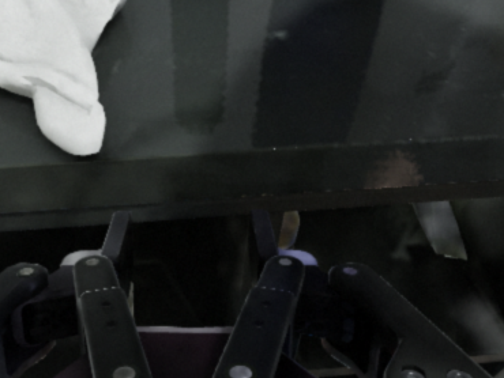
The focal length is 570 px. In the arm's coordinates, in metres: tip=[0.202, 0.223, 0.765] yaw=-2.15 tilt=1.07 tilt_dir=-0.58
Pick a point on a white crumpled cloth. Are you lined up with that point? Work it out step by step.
White crumpled cloth: at (7, 19)
Where the gripper would land if it went straight down: below the picture
Error right in the picture ≈ -0.088 m
Error up in the picture ≈ 0.101 m
Picture right, in the arm's axes = (cos(yaw), sin(yaw)) = (cos(-2.15), sin(-2.15)) = (-0.547, -0.837)
Picture up, in the arm's axes = (-sin(yaw), cos(yaw)) = (0.837, -0.547)
Move = error right × picture right + error up × picture up = -0.088 × (-0.547, -0.837) + 0.101 × (0.837, -0.547) = (0.133, 0.018) m
Goal = tip + move = (0.202, 0.223) + (0.133, 0.018) = (0.335, 0.241) m
Distance to move = √(0.133² + 0.018²) = 0.134 m
Lined up (within 0.02 m)? 0.134 ≥ 0.02, so no
